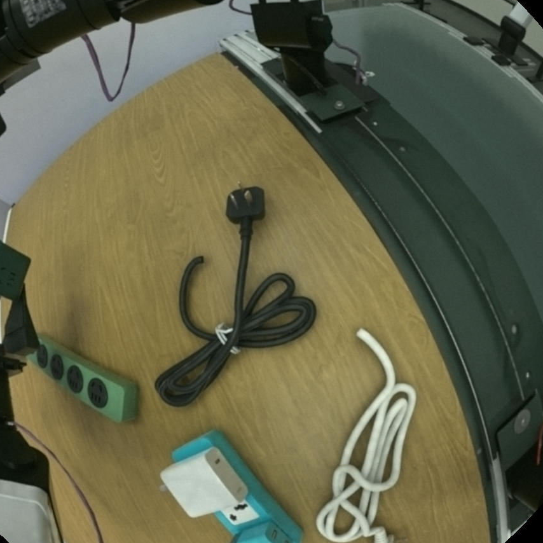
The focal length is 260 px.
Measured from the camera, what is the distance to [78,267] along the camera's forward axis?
1.006ft

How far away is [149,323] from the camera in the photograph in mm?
259

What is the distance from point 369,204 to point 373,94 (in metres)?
0.183

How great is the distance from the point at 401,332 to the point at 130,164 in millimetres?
432

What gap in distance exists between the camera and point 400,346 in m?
0.207

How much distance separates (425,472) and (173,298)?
0.321 meters

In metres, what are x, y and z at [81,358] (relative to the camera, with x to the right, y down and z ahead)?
(-0.247, 0.116, 0.256)

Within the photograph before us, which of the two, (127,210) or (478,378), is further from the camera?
(127,210)

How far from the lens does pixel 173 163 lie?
31.8cm

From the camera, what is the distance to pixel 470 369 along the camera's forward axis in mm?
185

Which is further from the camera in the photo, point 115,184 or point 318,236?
point 115,184

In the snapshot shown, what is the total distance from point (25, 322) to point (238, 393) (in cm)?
24.3

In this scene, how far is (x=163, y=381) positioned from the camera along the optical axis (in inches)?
9.18

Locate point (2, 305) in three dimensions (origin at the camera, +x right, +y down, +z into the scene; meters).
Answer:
(-0.608, 0.084, 0.345)

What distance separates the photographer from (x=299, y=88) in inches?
11.74

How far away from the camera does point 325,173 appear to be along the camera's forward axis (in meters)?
0.268

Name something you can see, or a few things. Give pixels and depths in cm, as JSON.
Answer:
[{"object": "dark green travel adapter", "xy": [4, 259], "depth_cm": 15.9}, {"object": "green power strip", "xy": [117, 399], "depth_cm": 21.1}, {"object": "white square charger plug", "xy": [217, 486], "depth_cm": 14.7}]

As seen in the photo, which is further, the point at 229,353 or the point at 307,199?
the point at 307,199
